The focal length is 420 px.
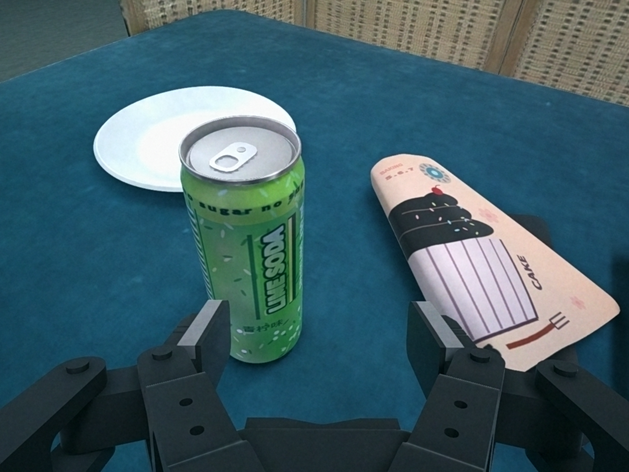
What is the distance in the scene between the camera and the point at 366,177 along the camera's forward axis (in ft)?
1.367

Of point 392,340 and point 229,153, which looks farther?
point 392,340

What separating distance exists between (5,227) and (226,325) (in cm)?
30.8

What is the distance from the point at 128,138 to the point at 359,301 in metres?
0.311

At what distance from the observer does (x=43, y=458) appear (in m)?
0.081

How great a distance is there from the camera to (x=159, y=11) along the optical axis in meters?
0.703

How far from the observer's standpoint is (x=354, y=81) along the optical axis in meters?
0.577

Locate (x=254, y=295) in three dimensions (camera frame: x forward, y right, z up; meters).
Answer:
(0.213, -0.031, -0.030)

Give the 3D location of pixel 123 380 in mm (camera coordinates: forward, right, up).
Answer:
(104, -48, -36)

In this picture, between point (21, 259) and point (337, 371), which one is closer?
point (337, 371)

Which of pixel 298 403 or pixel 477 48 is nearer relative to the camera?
pixel 298 403

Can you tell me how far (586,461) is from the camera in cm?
9.8

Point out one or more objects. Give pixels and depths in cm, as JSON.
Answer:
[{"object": "green can", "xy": [265, 267], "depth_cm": 20.0}]

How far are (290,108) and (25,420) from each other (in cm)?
47.4

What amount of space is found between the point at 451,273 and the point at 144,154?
32.9cm

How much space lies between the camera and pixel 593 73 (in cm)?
82.3

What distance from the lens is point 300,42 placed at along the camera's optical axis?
67.5 centimetres

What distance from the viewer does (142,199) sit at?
382 millimetres
